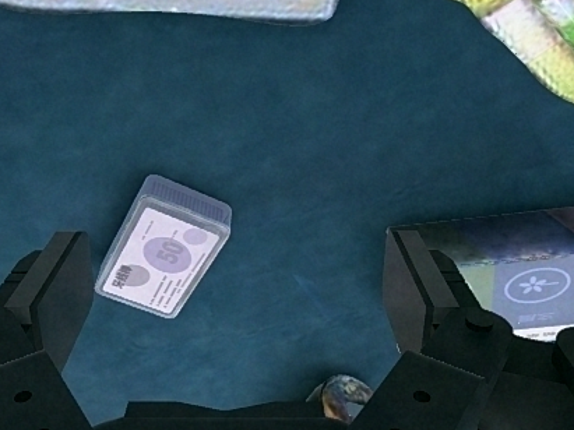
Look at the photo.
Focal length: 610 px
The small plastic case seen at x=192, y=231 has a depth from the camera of 360 mm.
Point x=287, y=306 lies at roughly 438 mm from the camera.
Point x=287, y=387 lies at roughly 497 mm from the camera.
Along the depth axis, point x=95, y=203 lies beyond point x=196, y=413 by 281 mm.
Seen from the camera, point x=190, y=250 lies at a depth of 370 mm.
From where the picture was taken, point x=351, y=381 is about 485 mm away.
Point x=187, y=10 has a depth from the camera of 292 mm.
